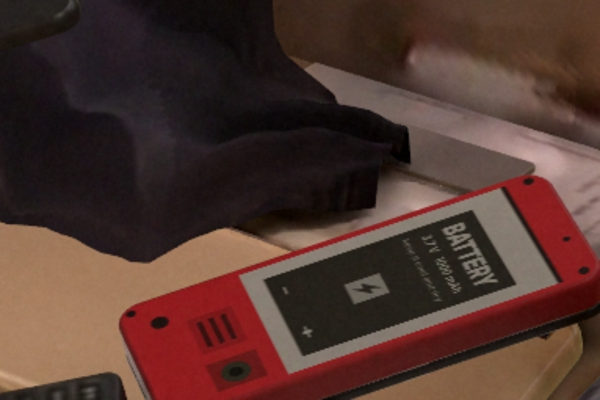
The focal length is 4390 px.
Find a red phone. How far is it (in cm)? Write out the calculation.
Location: (320, 347)
Edges: (139, 386), (585, 237)
Span in pixels = sqrt((585 - 139)**2 + (386 - 237)**2) = 470 px
Real span ~ 11.3 cm
Depth = focal length * real span / span in pixels = 4390 * 11.3 / 470 = 105.5 cm
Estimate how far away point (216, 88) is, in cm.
110.0
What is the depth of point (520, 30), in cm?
112.3
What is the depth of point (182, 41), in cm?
111.2
